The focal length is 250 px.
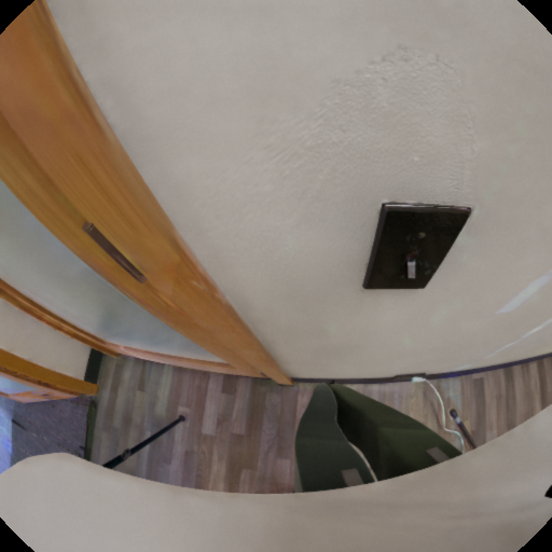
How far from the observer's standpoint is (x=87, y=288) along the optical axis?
0.387 m

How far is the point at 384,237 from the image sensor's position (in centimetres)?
16.9

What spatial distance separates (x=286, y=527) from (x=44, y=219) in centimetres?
31.3

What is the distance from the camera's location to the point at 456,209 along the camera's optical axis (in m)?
0.136

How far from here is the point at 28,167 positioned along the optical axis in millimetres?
124

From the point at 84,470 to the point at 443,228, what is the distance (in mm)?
217

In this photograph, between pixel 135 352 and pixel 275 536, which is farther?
pixel 135 352

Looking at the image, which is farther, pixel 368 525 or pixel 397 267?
pixel 397 267

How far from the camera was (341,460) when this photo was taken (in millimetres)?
59

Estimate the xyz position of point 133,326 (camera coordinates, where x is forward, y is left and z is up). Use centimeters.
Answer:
(57.9, 37.3, -13.1)

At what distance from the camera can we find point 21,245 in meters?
0.269

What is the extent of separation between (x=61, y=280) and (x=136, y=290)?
0.238 metres

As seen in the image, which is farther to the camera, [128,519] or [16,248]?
[16,248]

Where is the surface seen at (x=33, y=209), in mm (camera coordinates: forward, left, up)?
(171, 253, 69)

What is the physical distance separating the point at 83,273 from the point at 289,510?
1.429 feet

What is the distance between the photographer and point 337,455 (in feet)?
0.203

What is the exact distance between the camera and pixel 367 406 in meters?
0.098
